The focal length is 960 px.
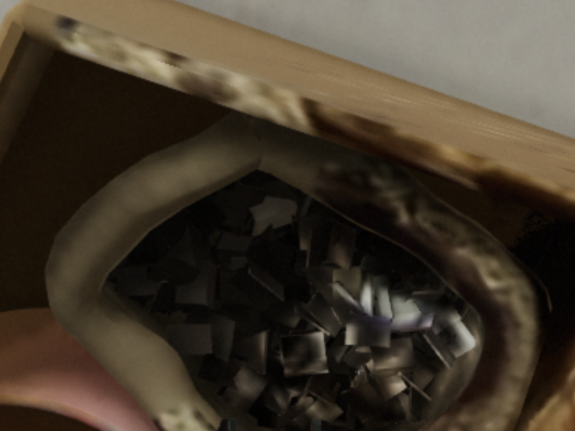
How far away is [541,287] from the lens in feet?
0.672

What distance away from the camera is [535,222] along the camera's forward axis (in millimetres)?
246

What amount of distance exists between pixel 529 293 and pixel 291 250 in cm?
5.6

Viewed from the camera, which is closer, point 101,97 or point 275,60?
point 275,60

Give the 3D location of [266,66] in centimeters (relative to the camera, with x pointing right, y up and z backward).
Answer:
(-0.4, 2.9, -19.1)

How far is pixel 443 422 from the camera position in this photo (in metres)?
0.215

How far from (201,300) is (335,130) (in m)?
0.058

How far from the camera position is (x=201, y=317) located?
0.223 meters

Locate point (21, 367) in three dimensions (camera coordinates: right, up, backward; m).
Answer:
(-0.060, -0.034, -0.213)

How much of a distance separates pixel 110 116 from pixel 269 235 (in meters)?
0.051

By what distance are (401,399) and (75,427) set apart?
0.297ft

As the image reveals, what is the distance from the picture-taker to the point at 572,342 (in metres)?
0.217

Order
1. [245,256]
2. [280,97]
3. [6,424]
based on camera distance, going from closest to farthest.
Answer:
1. [280,97]
2. [245,256]
3. [6,424]

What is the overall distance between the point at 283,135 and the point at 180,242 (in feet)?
0.130

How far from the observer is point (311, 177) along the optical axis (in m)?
0.191

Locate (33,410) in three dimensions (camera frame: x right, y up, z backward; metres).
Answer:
(-0.069, -0.053, -0.257)

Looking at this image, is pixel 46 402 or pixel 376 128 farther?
pixel 46 402

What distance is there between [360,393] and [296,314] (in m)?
0.023

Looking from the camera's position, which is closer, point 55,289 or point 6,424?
point 55,289

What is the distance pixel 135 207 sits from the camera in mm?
193

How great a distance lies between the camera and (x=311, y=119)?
17.4 cm

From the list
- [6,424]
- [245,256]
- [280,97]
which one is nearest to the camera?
[280,97]

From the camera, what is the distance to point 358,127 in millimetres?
175
